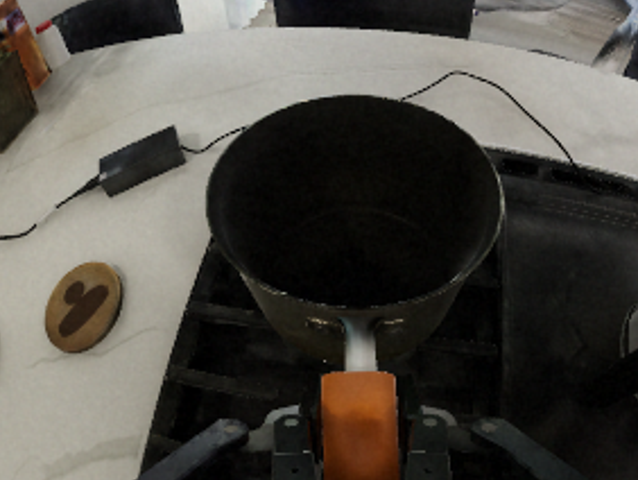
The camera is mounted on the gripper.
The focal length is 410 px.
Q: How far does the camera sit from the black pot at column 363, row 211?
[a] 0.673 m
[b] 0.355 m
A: b
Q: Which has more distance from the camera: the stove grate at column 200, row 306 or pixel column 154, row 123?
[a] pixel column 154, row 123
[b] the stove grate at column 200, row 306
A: a
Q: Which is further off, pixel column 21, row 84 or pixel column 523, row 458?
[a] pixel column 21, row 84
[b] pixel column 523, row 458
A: a
